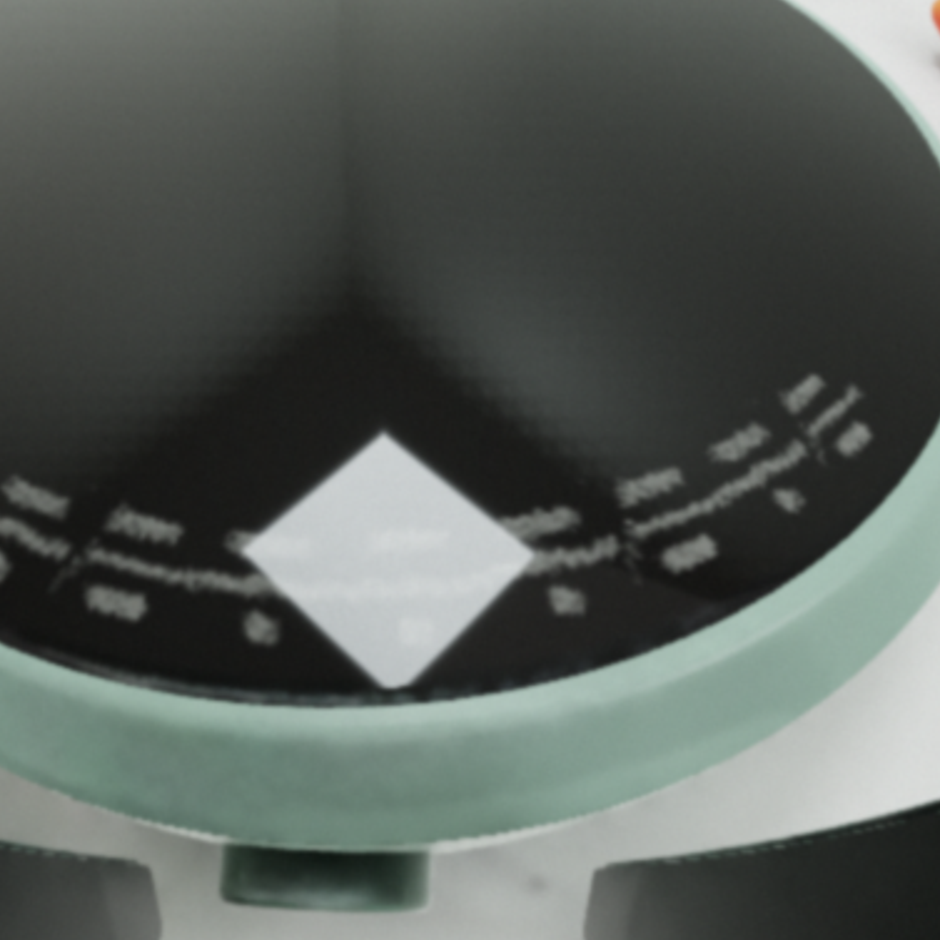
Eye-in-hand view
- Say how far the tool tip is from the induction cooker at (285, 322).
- Around 7.2 cm.
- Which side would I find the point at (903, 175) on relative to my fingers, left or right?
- Right.
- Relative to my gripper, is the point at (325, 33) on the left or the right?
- Left.
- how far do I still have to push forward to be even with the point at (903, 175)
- Around 5.5 cm.
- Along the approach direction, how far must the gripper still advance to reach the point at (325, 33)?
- Around 8.3 cm.
